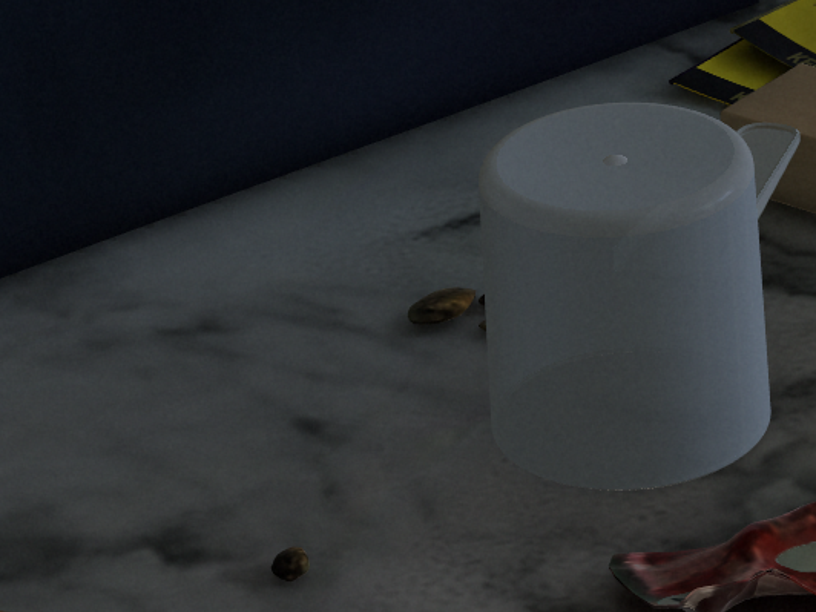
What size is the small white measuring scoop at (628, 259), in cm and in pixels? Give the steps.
Actual span ≈ 6.3 cm
Edge pixels: (604, 489), (645, 103)
Span in pixels = sqrt((645 - 604)^2 + (489 - 103)^2) = 388 px
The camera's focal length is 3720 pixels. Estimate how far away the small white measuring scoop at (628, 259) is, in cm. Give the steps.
Distance = focal length * actual span / span in pixels = 3720 * 6.3 / 388 = 60.4 cm
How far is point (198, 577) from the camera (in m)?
0.577
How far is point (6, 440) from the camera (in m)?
0.618
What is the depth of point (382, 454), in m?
0.605
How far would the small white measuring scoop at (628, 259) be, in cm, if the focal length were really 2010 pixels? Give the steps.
Distance = focal length * actual span / span in pixels = 2010 * 6.3 / 388 = 32.6 cm
